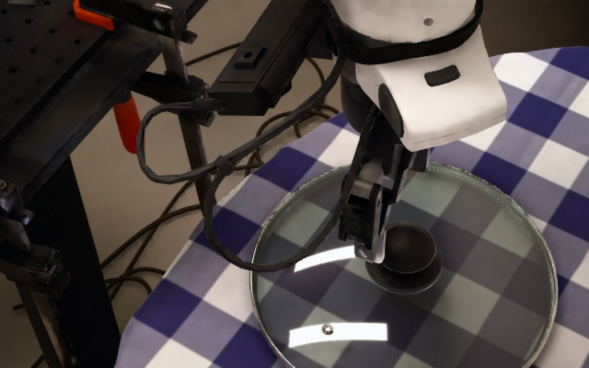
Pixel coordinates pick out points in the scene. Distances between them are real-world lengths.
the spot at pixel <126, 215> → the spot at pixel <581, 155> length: 106.4 cm
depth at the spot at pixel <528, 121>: 99.9 cm
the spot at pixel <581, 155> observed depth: 97.2 cm
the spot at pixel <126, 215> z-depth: 188.4 cm
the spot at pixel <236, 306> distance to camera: 88.0 cm
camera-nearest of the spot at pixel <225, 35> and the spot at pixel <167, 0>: the spot at pixel <167, 0>
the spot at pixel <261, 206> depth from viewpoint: 94.4 cm
